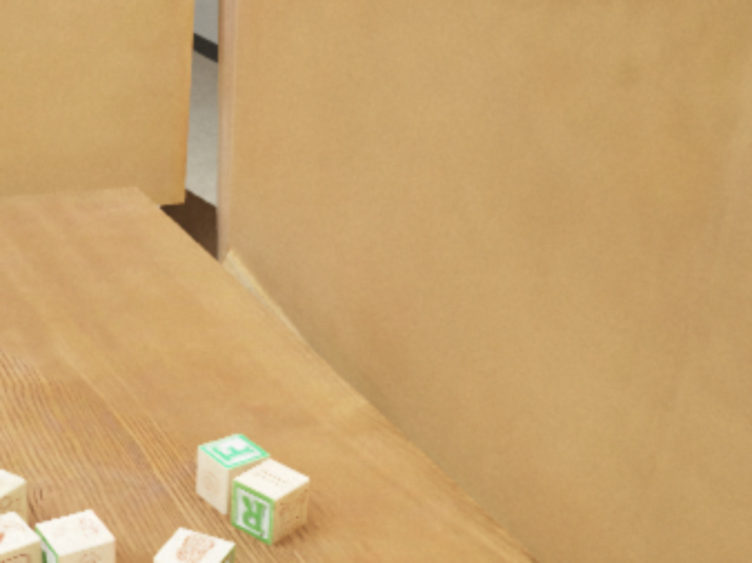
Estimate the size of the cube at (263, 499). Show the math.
True size ≈ 4.8 cm
Edges: (231, 483), (306, 520)
Size in the image = √((306 − 231)² + (520 − 483)²) = 84 px
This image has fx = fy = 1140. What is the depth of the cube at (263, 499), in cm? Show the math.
Distance from the camera = focal length × true size ÷ size in the image = 1140 × 4.8 ÷ 84 = 65.1 cm
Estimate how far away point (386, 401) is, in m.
0.794
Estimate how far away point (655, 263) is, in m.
0.514
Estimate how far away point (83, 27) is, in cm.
108.6
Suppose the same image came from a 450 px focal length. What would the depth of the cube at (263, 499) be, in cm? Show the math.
Distance from the camera = focal length × true size ÷ size in the image = 450 × 4.8 ÷ 84 = 25.7 cm
